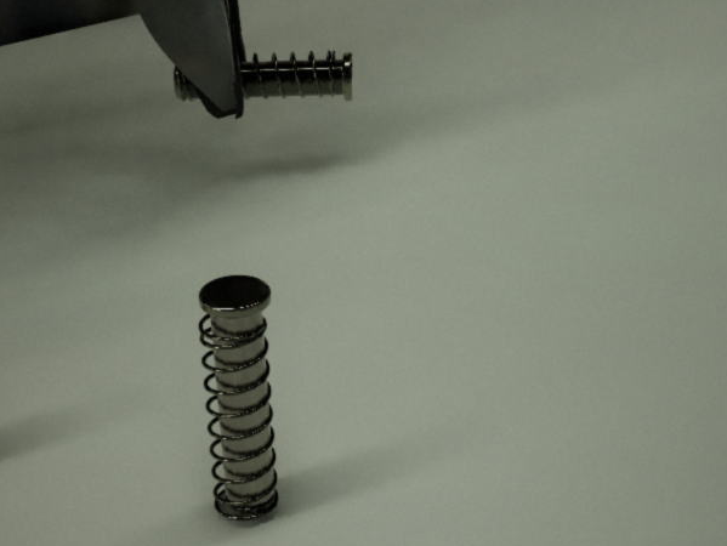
[request] What's the extra depth of the metal pin at pixel (341, 86) beyond the point at (480, 428)?
A) 13 cm
B) 31 cm
C) 20 cm
D) 8 cm
[reply] A
[request] Out of the point at (244, 411) and the point at (367, 164), which is closer in?
A) the point at (244, 411)
B) the point at (367, 164)
[reply] A
[request] what depth is the metal spring at pixel (263, 328) at
A) 24 cm
B) 40 cm
[reply] B
[request] Estimate how far the metal spring at pixel (263, 328) lies from the metal pin at pixel (341, 86) in the physical scene.
A) 28 cm
B) 14 cm
C) 19 cm
D) 10 cm
[reply] C
[request] The point at (341, 363) to the point at (244, 411), how far?
A) 8 cm
B) 12 cm
[reply] A
